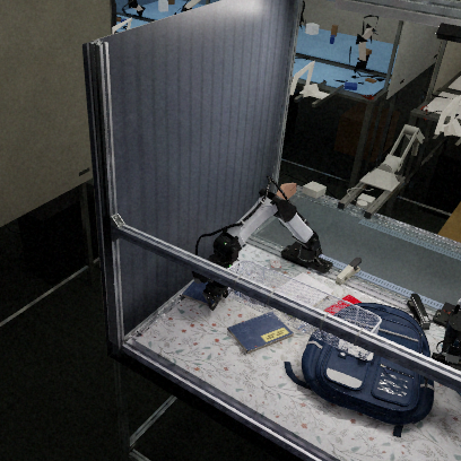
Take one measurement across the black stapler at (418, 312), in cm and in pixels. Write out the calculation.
Real size ≈ 13.4 cm
Edges: (410, 296), (427, 329)
Size in pixels = √((427 − 410)² + (329 − 296)²) = 37 px
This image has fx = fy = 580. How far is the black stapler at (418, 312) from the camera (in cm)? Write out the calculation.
Depth = focal length × real size ÷ size in pixels = 580 × 13.4 ÷ 37 = 210.1 cm
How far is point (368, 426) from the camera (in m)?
1.653
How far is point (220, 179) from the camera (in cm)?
209.7
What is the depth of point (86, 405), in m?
2.630
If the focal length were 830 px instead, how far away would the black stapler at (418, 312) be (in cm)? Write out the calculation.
Depth = focal length × real size ÷ size in pixels = 830 × 13.4 ÷ 37 = 300.6 cm
